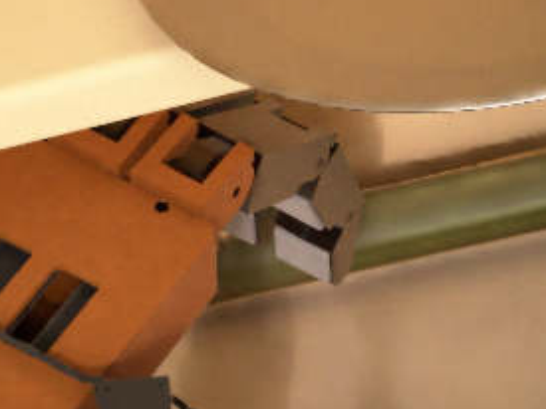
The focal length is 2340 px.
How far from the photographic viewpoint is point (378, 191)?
1043 millimetres

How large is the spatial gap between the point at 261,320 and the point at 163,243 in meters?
0.249

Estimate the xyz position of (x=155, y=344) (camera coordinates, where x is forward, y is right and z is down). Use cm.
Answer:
(81.2, -4.1, 4.9)

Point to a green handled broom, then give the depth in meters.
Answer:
(503, 215), 1.030 meters

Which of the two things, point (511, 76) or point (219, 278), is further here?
point (219, 278)

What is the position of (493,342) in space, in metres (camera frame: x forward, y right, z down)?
(1.014, 0.095, 0.059)

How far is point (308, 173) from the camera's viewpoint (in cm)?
89.3

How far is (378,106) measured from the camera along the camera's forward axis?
0.687 meters

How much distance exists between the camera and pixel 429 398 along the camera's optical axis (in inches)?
39.37

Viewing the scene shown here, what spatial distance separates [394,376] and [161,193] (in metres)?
0.223

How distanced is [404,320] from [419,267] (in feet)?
0.107

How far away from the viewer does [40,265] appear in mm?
809

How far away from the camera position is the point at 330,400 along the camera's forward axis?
1013mm

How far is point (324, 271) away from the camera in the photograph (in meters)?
0.971

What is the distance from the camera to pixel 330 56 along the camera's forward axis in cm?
72.7

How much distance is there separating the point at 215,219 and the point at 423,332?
0.724 feet
